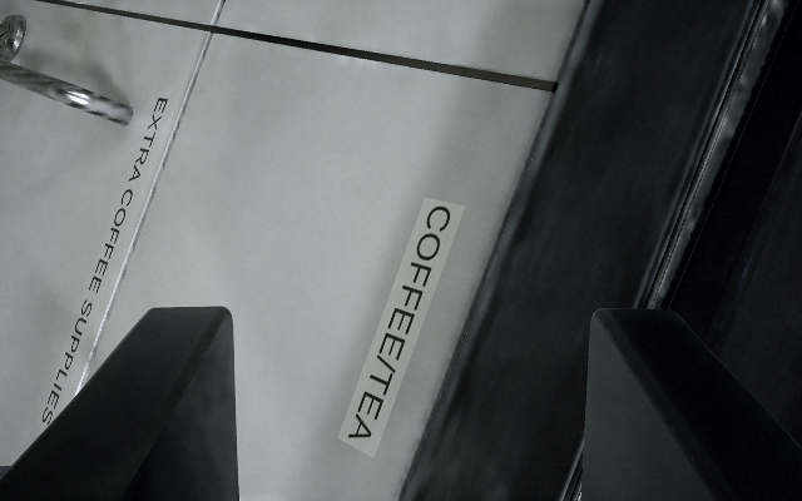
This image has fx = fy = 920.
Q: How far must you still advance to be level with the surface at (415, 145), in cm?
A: 15.3 centimetres.
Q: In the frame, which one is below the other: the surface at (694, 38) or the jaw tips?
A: The jaw tips.
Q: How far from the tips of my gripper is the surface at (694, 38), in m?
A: 0.115 metres.
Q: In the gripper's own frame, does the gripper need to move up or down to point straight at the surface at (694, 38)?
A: Up.
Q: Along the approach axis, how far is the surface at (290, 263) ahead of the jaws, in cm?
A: 17.0 centimetres.
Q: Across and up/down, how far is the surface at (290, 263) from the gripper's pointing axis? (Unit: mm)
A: Left by 32 millimetres; down by 30 millimetres.
